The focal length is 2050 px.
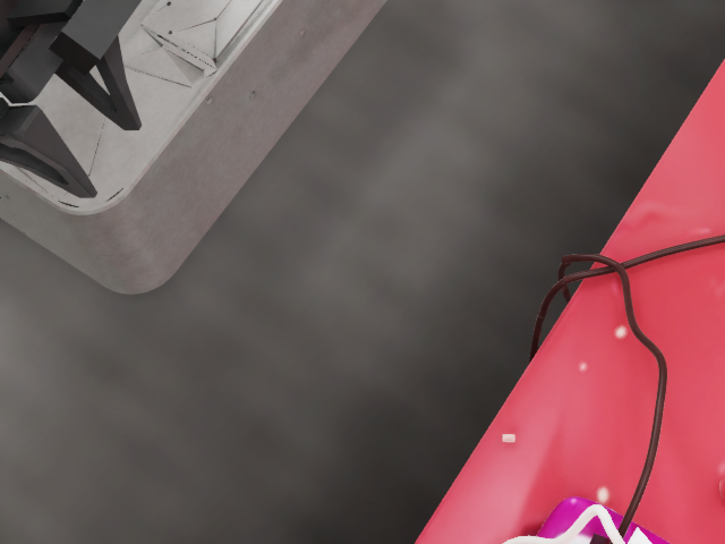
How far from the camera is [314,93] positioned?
6.729 feet

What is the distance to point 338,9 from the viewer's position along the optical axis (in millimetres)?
1995

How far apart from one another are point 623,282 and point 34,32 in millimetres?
367

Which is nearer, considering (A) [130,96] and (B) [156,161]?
(A) [130,96]

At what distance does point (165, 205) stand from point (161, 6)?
18.5 centimetres

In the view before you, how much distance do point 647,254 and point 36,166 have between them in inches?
14.13

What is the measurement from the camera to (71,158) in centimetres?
105.1

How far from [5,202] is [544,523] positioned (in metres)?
0.970

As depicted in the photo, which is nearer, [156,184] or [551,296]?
[551,296]

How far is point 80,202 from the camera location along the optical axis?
5.991 feet

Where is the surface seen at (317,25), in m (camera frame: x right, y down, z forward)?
(-0.043, -0.238, 1.975)

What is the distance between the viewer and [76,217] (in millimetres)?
1828

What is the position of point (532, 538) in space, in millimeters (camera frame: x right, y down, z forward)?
(88, 138, 1057)

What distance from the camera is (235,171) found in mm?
1989

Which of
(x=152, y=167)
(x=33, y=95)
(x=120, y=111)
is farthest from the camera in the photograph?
(x=152, y=167)

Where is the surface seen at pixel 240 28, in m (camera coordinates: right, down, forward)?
(-0.112, -0.223, 1.875)

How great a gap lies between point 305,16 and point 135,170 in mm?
239

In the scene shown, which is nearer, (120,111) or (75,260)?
(120,111)

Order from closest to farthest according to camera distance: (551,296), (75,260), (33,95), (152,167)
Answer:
1. (33,95)
2. (551,296)
3. (152,167)
4. (75,260)

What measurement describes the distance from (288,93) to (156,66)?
0.173 m

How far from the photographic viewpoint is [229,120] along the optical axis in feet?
6.298

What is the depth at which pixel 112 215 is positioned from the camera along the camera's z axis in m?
1.835

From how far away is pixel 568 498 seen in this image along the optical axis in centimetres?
111.9
